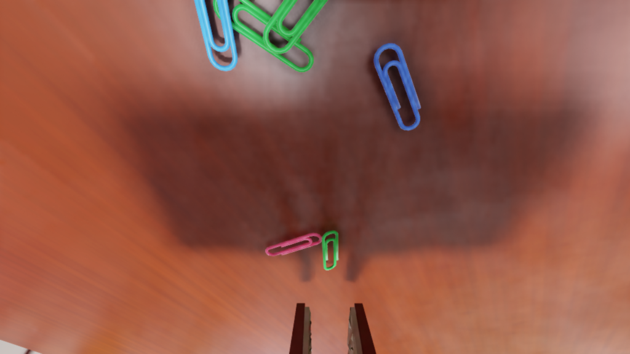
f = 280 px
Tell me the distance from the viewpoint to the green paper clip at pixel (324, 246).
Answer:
It's roughly 12.2 centimeters from the lens.
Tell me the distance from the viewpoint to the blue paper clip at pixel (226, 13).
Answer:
It's roughly 6.5 centimeters from the lens.
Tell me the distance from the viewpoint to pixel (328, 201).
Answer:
It's roughly 11.1 centimeters from the lens.
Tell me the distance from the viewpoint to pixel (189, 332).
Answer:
It's roughly 19.1 centimeters from the lens.
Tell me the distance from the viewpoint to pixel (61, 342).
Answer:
It's roughly 20.0 centimeters from the lens.
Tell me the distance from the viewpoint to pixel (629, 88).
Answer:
It's roughly 8.2 centimeters from the lens.
